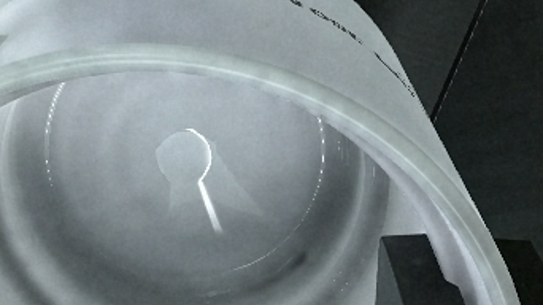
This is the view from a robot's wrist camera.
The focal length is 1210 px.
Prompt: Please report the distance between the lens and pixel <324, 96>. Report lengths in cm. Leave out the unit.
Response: 12.9

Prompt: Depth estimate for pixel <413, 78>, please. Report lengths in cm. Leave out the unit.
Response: 27.6

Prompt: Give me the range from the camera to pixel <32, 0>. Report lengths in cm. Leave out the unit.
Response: 16.8

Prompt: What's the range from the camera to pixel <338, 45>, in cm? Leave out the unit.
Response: 15.5

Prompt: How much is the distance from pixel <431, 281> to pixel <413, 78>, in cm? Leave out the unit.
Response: 12.9

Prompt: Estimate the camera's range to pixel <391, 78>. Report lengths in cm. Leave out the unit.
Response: 16.2

